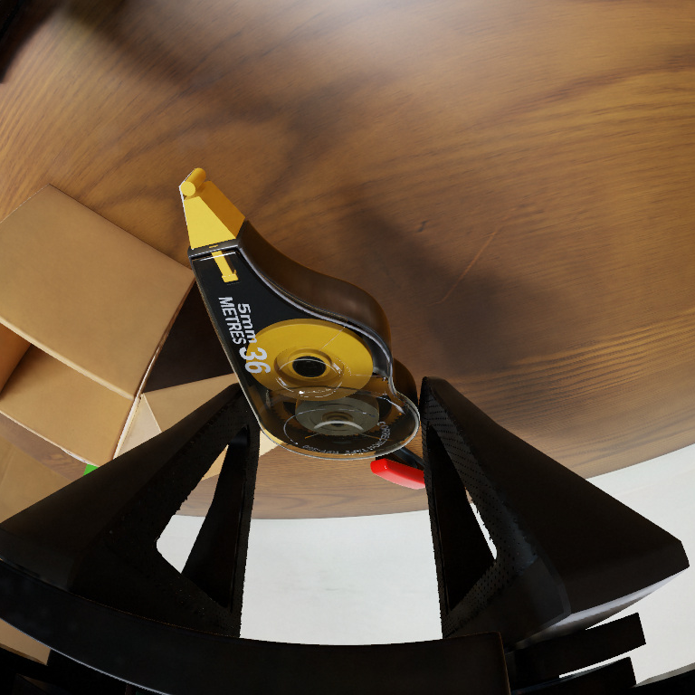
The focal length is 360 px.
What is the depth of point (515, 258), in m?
0.20
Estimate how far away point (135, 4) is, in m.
0.09
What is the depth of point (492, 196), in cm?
17.0
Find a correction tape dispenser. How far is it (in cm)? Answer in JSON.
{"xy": [301, 375], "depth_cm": 8.1}
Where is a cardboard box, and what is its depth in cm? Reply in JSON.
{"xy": [93, 310], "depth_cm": 15.8}
